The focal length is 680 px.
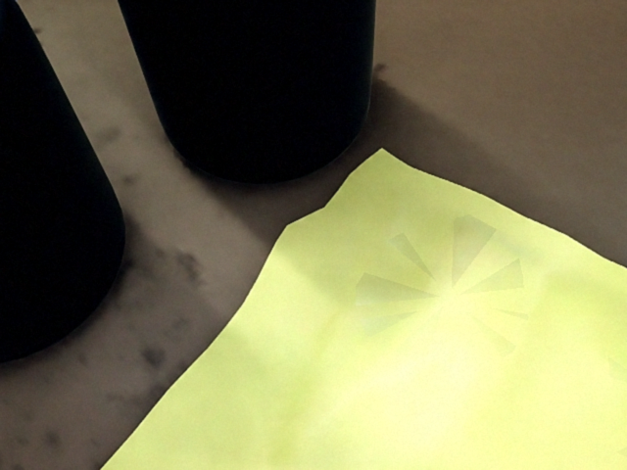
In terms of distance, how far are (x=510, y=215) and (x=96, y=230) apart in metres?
0.117

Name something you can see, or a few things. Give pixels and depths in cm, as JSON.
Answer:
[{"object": "yellow sheet", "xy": [489, 408], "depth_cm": 17.0}]

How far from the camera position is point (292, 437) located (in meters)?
0.168

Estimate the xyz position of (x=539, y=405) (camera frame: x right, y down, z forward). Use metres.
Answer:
(0.057, 0.043, 0.170)

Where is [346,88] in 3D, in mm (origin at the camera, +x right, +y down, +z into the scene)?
(9, -41, 188)

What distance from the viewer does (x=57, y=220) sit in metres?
0.155

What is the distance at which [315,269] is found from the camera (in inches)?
7.57

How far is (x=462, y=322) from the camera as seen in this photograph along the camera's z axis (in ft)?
0.598

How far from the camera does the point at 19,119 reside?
13.4 cm

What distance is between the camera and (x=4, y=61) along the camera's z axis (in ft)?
0.423

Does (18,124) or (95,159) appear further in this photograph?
(95,159)

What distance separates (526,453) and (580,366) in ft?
0.091

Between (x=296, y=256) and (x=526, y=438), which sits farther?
(x=296, y=256)

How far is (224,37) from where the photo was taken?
0.514 ft

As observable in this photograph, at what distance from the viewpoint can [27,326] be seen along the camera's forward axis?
0.554ft

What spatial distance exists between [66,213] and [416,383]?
0.315 ft

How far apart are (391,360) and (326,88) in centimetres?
7.4

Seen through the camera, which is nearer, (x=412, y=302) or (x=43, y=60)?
(x=43, y=60)
